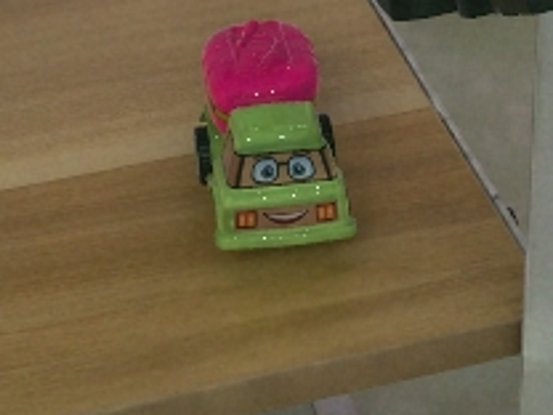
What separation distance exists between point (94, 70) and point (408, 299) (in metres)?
0.112

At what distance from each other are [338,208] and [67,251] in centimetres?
6.1

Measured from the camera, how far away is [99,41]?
65.7 centimetres

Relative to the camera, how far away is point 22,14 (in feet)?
2.185

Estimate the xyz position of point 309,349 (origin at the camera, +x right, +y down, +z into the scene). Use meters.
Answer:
(0.007, 0.030, 0.567)

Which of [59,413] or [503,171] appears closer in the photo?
[59,413]

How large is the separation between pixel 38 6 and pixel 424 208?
12.4 centimetres

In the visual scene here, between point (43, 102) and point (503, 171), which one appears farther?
point (503, 171)

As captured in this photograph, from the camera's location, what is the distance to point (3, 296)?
581 millimetres

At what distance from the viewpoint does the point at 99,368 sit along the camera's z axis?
0.563 metres

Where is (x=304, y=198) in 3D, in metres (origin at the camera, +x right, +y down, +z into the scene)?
(0.006, -0.002, 0.582)

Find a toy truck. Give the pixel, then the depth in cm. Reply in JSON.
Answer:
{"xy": [283, 155], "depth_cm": 57.9}

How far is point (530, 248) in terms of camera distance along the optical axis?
55.8 cm

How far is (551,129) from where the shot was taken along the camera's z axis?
541mm

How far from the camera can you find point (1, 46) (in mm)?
655

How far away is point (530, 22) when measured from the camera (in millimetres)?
943

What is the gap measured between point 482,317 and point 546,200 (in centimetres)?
3.6
